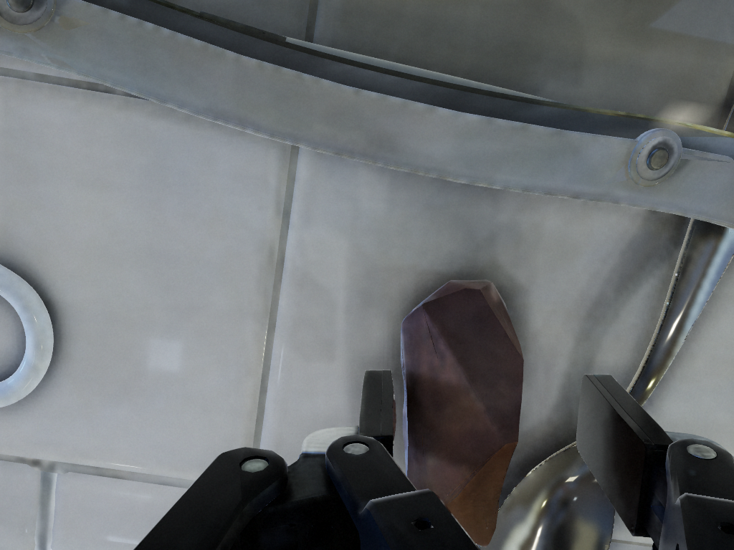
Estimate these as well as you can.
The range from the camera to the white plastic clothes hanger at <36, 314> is 17 centimetres.
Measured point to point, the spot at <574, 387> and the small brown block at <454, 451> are 5 centimetres apart.
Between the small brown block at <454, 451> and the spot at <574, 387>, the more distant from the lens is the spot at <574, 387>.
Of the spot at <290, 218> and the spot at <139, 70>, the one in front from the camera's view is the spot at <139, 70>.
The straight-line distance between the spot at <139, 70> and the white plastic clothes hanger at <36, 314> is 9 centimetres.
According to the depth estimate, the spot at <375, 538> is 9 centimetres from the camera.
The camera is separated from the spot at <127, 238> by 17 centimetres.
